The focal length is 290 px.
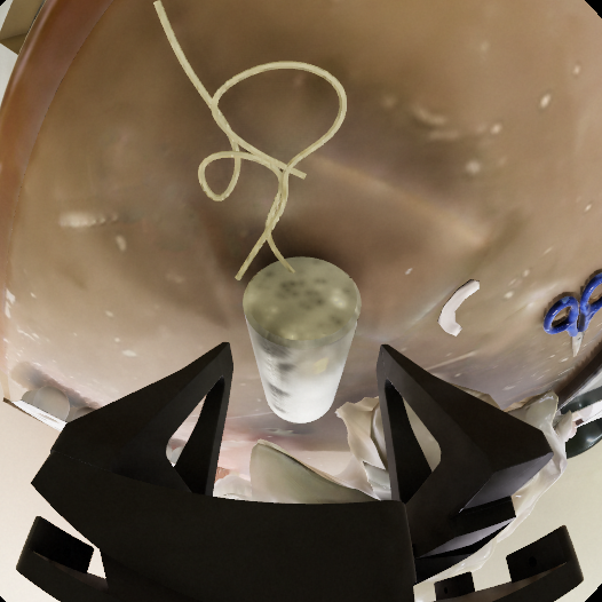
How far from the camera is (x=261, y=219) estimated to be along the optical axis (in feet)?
0.27

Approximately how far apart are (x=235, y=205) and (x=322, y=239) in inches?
1.12

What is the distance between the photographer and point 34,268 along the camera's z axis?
0.312 feet

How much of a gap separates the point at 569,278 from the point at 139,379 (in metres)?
0.27

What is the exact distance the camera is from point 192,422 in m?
0.26

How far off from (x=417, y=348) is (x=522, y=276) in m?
0.06

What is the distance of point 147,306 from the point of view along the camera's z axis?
0.12 meters

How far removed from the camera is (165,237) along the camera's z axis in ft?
0.28

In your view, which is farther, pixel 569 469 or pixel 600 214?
pixel 569 469

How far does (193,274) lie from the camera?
3.93 inches

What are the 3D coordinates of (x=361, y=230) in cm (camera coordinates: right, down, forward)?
(1.8, -2.1, 8.4)

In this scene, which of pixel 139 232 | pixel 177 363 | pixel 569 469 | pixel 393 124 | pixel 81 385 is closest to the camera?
pixel 393 124

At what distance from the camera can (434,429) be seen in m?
0.06

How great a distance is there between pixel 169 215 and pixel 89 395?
27.4 cm

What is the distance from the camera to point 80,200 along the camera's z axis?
0.237 feet

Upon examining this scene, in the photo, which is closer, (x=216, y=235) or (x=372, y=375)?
(x=216, y=235)

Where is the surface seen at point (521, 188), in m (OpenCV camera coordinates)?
(0.069, -0.035, 0.067)
